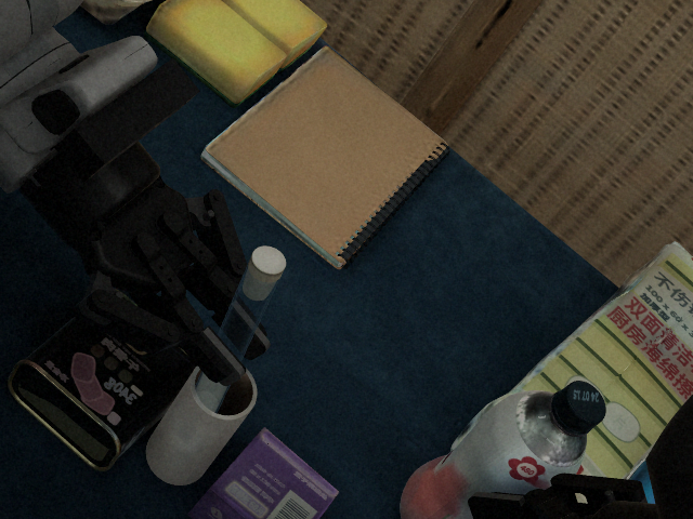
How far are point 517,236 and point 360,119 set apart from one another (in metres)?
0.18

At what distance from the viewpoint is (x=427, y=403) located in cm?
102.4

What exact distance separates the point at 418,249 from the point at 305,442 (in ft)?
0.78

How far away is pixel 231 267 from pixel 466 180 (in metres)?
0.43

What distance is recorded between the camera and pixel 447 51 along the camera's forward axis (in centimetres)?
162.4

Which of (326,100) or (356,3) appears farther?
(356,3)

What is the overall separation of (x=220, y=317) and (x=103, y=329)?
8.1cm

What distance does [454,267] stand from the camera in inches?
44.30

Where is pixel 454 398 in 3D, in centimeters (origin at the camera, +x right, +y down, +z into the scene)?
(8.7, 11.2, 104.0)

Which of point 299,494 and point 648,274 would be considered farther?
point 648,274

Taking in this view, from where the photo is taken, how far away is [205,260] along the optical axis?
2.604 ft

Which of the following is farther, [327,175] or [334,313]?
[327,175]

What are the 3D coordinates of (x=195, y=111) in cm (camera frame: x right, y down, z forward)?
(-12.9, -12.6, 110.0)

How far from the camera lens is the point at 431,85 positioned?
166.5cm

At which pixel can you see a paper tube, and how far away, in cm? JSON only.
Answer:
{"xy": [184, 442], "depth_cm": 84.7}

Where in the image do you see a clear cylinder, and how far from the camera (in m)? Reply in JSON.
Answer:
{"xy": [236, 335], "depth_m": 0.779}

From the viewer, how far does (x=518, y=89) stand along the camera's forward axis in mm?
1603

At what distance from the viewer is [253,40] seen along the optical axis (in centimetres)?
113.1

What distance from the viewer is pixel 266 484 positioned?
2.838 feet

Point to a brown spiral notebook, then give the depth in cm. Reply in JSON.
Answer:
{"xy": [302, 159], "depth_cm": 110.6}
